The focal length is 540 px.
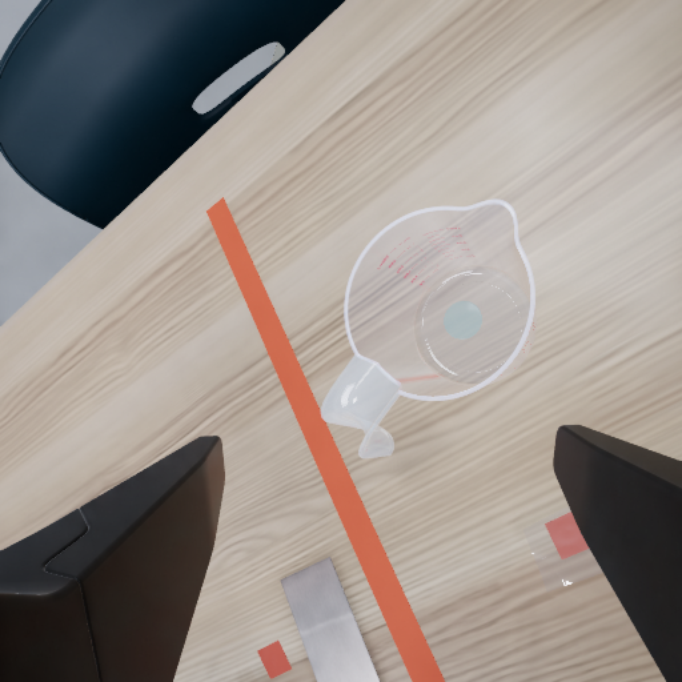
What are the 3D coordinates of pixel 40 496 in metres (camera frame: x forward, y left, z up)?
(0.498, 0.278, -0.143)

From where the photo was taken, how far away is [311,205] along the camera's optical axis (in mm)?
396

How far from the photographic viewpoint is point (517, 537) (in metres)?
0.305

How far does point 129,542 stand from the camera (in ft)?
0.217

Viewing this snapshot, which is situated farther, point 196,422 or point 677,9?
point 196,422

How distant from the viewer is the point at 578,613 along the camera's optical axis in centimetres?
28.7

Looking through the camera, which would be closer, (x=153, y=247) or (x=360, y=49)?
(x=360, y=49)

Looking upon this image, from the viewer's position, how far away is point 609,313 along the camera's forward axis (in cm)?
29.7

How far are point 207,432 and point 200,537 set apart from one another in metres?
0.338

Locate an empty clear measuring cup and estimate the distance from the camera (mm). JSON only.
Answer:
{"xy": [437, 289], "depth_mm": 340}

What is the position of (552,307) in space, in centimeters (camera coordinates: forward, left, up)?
(31.1, -12.2, 2.0)

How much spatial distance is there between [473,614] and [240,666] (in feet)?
0.581

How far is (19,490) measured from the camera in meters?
0.513

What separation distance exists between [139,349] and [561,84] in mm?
371

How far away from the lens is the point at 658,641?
0.081m

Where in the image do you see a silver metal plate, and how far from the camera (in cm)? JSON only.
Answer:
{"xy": [323, 618], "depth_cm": 35.2}

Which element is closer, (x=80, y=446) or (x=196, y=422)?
(x=196, y=422)

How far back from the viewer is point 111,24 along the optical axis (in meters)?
0.478

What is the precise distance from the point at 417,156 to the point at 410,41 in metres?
0.085
